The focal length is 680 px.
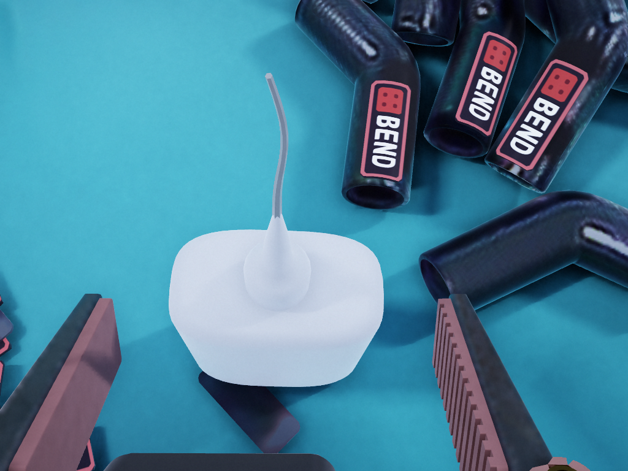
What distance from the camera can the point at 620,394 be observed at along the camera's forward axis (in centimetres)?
21.4

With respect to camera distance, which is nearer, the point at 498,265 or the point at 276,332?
the point at 276,332

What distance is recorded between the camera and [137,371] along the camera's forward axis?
21.6cm

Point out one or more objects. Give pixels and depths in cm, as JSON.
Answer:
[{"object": "white glue bottle", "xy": [244, 318], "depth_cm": 15.2}]

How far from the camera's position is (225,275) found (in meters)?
0.154

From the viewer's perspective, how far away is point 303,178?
0.238 meters

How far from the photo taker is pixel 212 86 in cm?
24.9

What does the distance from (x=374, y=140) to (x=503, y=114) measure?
0.196 ft

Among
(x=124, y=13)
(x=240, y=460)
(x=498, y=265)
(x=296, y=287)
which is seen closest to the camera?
(x=240, y=460)

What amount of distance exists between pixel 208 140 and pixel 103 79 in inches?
1.86

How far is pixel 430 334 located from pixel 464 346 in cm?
7.2

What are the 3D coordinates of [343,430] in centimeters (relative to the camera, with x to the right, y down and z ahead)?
(0.9, 6.1, 21.1)

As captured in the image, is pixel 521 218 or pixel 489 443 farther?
pixel 521 218

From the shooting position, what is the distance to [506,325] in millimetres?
221

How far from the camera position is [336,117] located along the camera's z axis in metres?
0.245

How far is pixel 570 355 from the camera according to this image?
0.218 meters

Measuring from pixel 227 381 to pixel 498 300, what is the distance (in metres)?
0.092

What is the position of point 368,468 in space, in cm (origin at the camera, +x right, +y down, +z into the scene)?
(1.7, 7.1, 20.7)
